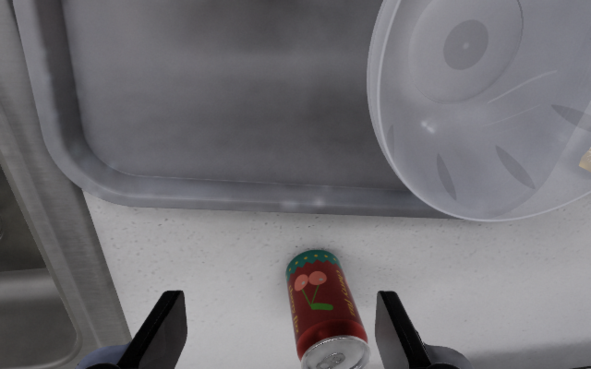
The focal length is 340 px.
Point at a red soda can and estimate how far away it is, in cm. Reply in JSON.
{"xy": [318, 319], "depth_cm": 26.0}
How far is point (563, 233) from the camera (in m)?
0.38
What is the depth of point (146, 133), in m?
0.26
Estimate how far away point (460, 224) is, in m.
0.35
